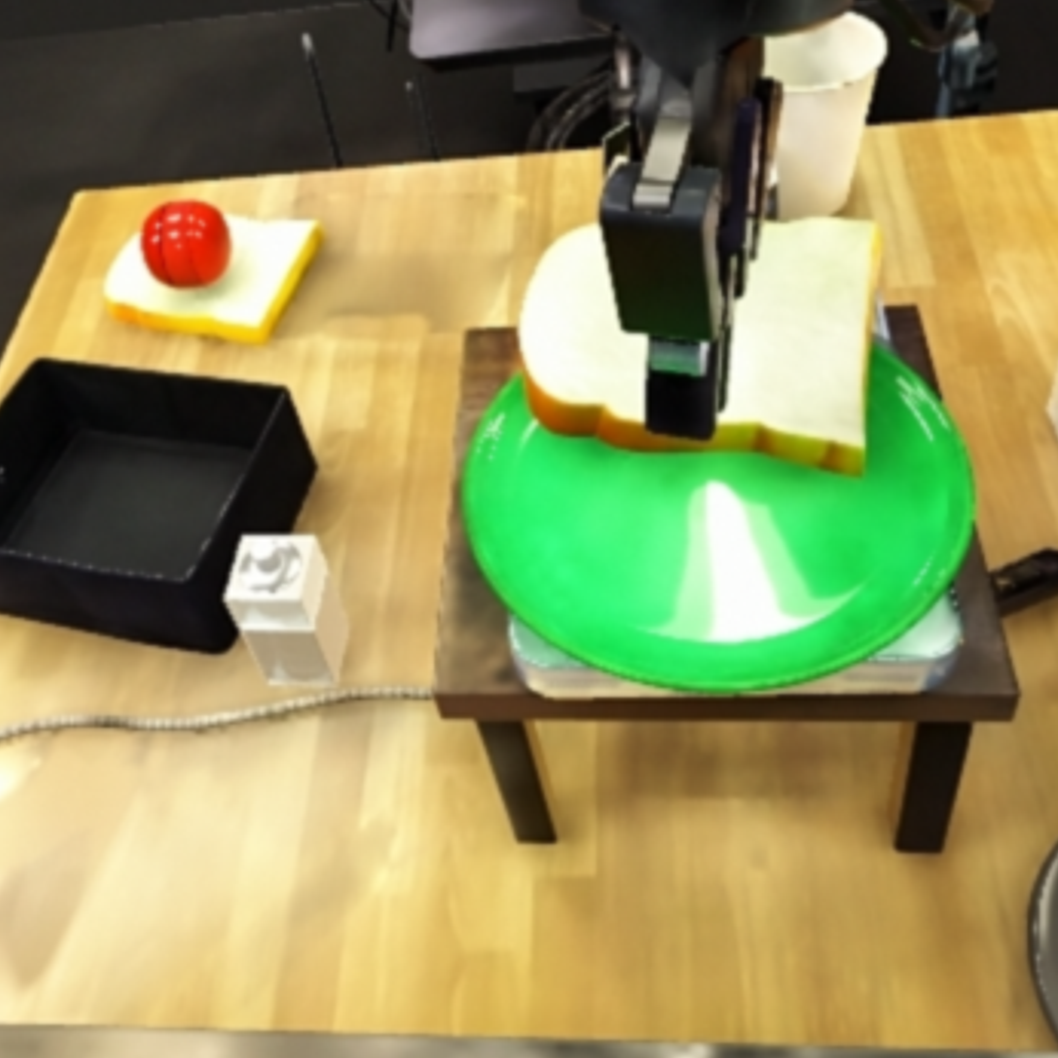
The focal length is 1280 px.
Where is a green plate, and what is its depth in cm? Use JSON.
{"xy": [600, 554], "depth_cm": 44.5}
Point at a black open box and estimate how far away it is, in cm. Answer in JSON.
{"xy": [120, 454], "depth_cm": 76.4}
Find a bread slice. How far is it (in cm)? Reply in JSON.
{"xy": [261, 255], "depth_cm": 85.7}
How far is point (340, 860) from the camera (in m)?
0.57
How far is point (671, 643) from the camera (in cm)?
41.7
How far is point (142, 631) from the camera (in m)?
0.66
